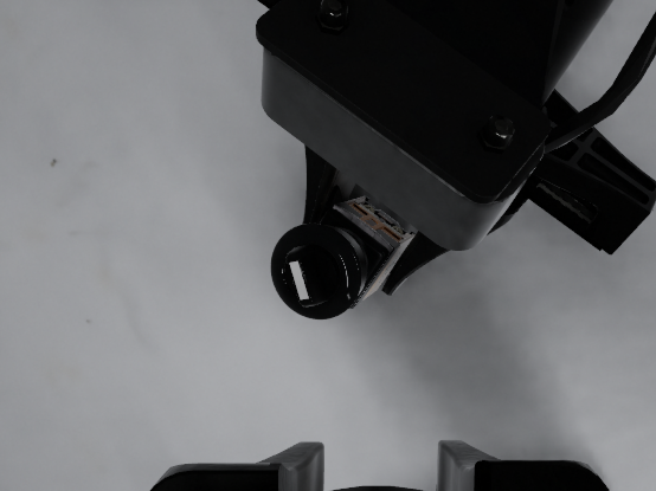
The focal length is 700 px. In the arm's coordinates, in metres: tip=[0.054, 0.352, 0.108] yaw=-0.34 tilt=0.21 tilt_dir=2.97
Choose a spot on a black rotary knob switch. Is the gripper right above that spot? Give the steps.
Black rotary knob switch: at (358, 236)
Spot straight below the gripper: (431, 378)
Error right in the picture ~ -0.021 m
Error up in the picture ~ 0.063 m
Picture right, in the arm's axes = (cos(yaw), sin(yaw)) = (cos(-0.34), sin(-0.34)) = (0.943, -0.333)
Picture up, in the arm's axes = (-sin(yaw), cos(yaw)) = (0.333, 0.943)
Move = error right * picture right + error up * picture up = -0.021 * (0.943, -0.333) + 0.063 * (0.333, 0.943) = (0.001, 0.066) m
New position = tip + move = (0.054, 0.352) + (0.001, 0.066) = (0.055, 0.418) m
Distance to move = sqrt(0.001**2 + 0.066**2) = 0.066 m
Lined up (within 0.02 m)? 0.066 >= 0.02, so no
